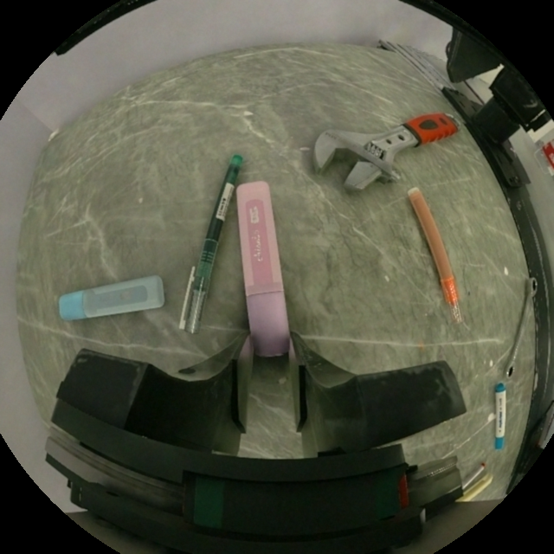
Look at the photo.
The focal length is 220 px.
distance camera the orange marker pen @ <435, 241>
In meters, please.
0.146m

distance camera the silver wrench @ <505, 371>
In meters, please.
0.134m

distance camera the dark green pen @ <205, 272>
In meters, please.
0.144m

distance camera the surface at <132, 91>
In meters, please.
0.192m

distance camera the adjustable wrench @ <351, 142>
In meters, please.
0.151m

